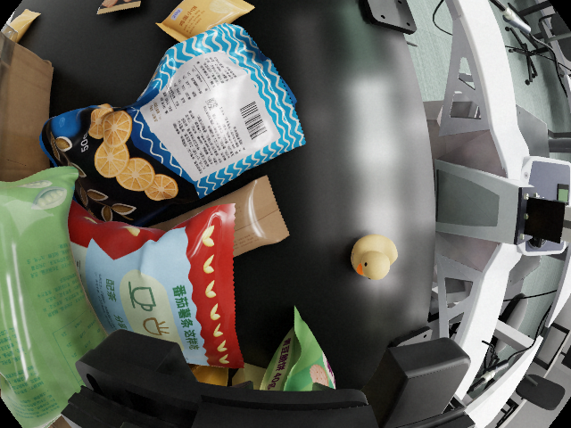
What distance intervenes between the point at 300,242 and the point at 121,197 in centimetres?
16.1

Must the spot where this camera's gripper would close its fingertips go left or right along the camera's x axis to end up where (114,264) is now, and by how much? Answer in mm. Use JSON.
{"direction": "left", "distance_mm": 106}

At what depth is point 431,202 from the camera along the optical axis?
0.802 ft

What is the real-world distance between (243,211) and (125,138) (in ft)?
0.354

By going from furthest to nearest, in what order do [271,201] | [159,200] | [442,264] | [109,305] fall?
[442,264]
[271,201]
[159,200]
[109,305]

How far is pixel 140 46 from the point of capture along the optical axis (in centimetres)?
16.1

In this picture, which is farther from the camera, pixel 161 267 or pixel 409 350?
pixel 161 267

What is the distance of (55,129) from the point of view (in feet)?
0.379

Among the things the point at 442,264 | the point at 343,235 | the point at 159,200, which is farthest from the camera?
the point at 442,264

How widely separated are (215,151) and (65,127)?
0.138 meters

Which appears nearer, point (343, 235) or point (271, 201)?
point (271, 201)

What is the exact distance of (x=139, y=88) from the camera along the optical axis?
0.170 metres

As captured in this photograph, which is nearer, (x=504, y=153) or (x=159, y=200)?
(x=159, y=200)

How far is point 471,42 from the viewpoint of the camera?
0.527 feet

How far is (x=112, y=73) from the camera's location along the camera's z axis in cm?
16.0

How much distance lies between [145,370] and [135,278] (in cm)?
10.7

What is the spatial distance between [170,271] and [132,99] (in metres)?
0.169

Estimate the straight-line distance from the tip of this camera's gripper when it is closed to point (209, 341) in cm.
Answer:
6.5

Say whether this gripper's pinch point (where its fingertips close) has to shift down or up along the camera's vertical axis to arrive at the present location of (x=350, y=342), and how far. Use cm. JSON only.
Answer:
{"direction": "down", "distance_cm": 4.7}

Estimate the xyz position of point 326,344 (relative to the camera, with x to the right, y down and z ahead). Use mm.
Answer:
(49, 156, 245)

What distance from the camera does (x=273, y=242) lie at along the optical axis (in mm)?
205

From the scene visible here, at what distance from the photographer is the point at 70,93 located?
151 mm

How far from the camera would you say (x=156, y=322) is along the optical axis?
12.8 cm

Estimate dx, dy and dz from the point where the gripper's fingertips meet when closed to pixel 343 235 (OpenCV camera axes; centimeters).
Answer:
(5.9, -9.2, 10.4)

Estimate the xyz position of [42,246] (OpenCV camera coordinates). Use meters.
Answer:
(-0.135, 0.018, 0.078)

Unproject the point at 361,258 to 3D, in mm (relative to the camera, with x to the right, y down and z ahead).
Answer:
(73, 42, 214)

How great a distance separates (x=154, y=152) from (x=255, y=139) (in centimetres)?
7.7
